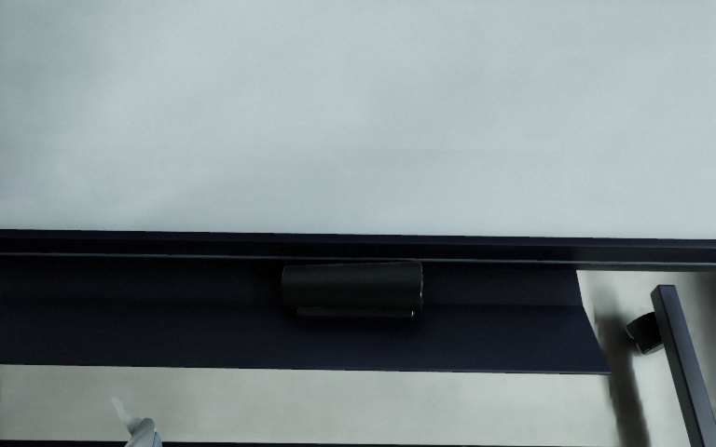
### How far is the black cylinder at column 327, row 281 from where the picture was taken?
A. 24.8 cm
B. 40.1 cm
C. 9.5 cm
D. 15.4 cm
D.

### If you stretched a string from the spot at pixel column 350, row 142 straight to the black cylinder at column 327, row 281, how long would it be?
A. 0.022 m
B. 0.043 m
B.

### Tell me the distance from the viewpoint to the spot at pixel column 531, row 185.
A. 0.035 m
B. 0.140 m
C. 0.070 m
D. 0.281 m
B.

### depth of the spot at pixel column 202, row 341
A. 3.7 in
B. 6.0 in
B.

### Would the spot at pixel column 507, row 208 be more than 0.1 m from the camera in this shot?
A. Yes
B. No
A.

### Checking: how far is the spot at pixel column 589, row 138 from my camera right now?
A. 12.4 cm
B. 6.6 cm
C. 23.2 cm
A.

